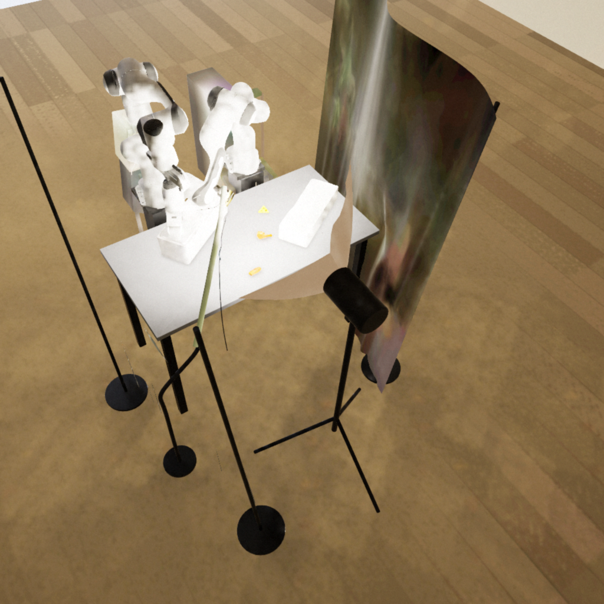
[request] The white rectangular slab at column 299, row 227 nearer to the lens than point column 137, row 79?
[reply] No.
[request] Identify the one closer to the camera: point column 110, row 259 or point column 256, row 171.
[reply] Point column 110, row 259.
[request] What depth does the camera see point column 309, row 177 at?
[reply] 3.06 m.
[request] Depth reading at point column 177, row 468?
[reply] 2.79 m.
